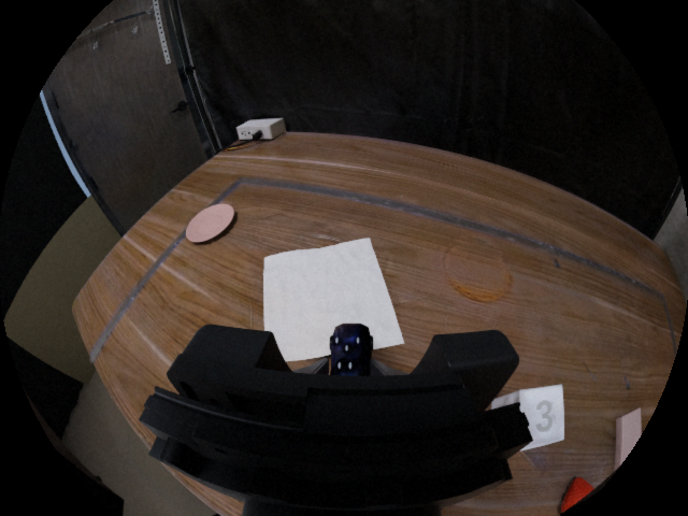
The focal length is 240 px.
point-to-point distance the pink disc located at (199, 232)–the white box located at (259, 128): 388 millimetres.
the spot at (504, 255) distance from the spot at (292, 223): 319 millimetres.
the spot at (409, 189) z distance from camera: 395 millimetres.
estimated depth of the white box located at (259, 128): 575 millimetres.
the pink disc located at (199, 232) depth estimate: 358 millimetres.
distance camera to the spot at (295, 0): 305 millimetres.
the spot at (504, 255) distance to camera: 289 millimetres.
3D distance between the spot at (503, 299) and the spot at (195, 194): 603 millimetres.
